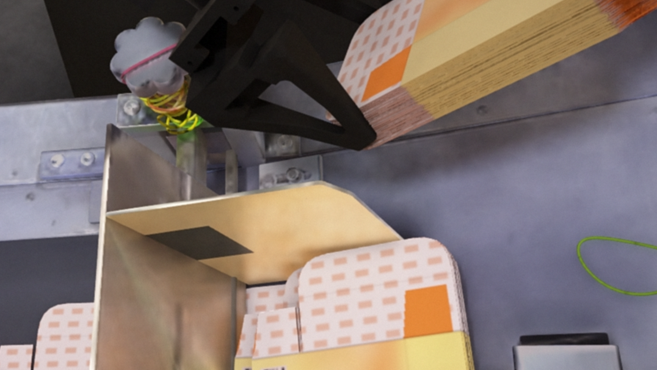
Depth-wise, of point (501,248) and point (359,102), the nearer is point (359,102).
Taking depth into account, the gray scalloped knob at (141,75) and point (206,195) are 99 mm apart.
Relative to point (302,216), the green rubber band at (628,241) is further back by 65 mm.
Measured from the camera, the closer of point (73,24) and point (172,284) is point (172,284).
From the viewpoint of this photo, the gray scalloped knob at (141,75) is 409 mm away.
